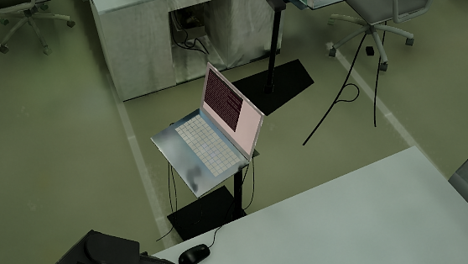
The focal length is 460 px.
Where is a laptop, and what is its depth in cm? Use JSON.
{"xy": [187, 136], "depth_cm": 176.8}
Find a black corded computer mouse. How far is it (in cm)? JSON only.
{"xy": [201, 254], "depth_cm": 162.2}
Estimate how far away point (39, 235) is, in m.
2.55
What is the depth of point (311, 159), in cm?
279.8
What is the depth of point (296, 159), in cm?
280.3
